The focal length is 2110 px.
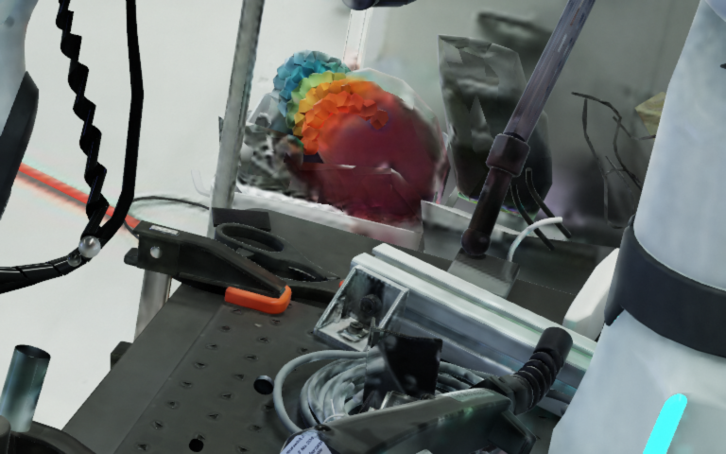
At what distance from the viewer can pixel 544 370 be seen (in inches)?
47.92

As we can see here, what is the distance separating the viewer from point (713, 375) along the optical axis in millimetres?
1066

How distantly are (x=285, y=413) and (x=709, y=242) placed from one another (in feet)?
0.912

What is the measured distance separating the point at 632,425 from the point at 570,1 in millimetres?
510

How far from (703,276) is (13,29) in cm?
38.8

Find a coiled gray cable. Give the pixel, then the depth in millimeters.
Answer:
(351, 372), 1223 millimeters

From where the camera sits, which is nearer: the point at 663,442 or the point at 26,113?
the point at 663,442

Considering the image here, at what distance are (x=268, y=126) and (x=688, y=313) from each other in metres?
1.652

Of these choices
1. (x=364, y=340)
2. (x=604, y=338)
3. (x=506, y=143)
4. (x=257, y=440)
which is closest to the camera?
(x=604, y=338)

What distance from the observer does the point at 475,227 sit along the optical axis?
1453 millimetres

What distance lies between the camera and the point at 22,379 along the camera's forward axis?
29.18 inches

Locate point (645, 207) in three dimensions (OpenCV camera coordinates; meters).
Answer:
(0.145, -0.010, 1.082)

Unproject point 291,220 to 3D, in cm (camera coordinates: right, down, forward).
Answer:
(-5.0, -0.4, 148.3)

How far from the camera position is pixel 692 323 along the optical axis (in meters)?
1.060

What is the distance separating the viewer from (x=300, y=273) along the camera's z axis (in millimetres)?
1402

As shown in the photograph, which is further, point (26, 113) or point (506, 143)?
point (506, 143)

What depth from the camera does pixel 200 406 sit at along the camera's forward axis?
121.6cm

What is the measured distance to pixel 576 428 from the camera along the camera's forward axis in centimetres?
113.1
